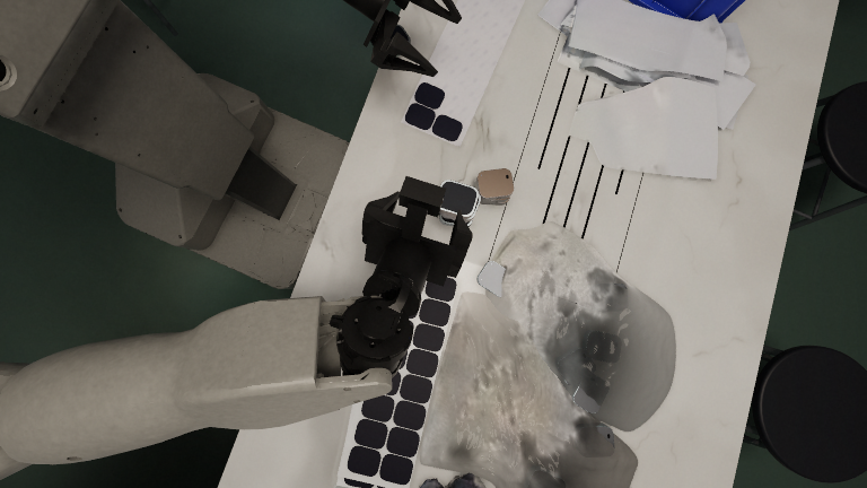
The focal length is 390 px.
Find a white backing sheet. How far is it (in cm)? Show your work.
Pixel: (482, 33)
Edges: (434, 49), (492, 74)
Span in pixels = √((492 − 434)² + (74 − 49)²) = 63 px
Physical span ≈ 11.7 cm
Distance from the camera = focal length × physical span / span in pixels = 390 × 11.7 / 63 = 72.4 cm
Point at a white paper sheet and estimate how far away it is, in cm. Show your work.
Pixel: (651, 120)
Edges: (573, 118), (717, 130)
Span in pixels = √((717 − 573)² + (130 − 118)²) = 144 px
Physical span ≈ 24.5 cm
Distance from the camera = focal length × physical span / span in pixels = 390 × 24.5 / 144 = 66.4 cm
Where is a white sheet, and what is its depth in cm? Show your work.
Pixel: (611, 23)
Edges: (572, 26), (726, 49)
Span in pixels = √((726 − 572)² + (49 − 26)²) = 156 px
Physical span ≈ 28.6 cm
Distance from the camera = focal length × physical span / span in pixels = 390 × 28.6 / 156 = 71.5 cm
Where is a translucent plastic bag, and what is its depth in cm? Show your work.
Pixel: (632, 353)
Edges: (497, 249), (665, 397)
Span in pixels = √((665 − 497)² + (397 − 249)²) = 224 px
Physical span ≈ 37.0 cm
Distance from the camera = focal length × physical span / span in pixels = 390 × 37.0 / 224 = 64.4 cm
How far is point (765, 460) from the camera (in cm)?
135.3
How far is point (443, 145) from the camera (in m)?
0.70
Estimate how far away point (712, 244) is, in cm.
68.9
